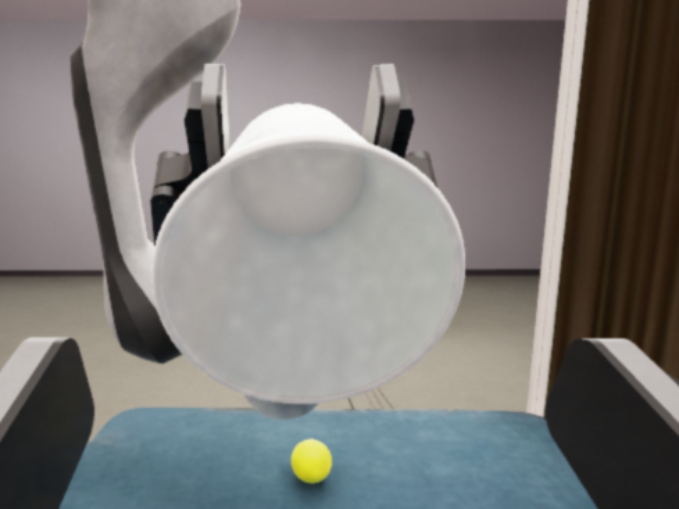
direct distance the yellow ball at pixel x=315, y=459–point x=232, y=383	18.6 inches
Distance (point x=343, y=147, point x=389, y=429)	26.7 inches
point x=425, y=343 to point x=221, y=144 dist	3.8 inches
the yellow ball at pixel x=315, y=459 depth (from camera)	21.4 inches
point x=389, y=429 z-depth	27.8 inches
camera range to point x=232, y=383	4.7 inches
